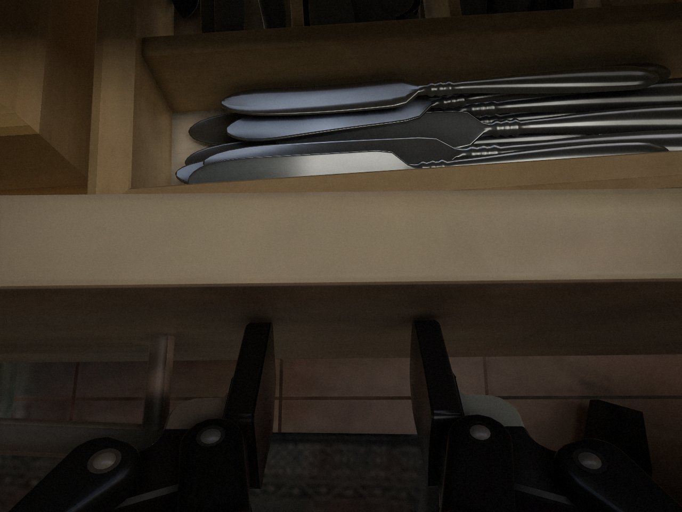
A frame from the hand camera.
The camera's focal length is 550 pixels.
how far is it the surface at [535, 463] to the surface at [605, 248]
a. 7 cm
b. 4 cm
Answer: b.
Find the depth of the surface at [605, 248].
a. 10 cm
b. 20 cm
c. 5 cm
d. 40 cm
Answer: a.
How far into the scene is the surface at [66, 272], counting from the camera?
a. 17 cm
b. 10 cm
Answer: b.
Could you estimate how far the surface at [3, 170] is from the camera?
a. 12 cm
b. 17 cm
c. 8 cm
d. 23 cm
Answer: d.
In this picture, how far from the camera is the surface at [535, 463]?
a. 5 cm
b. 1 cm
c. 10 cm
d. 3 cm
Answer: c.
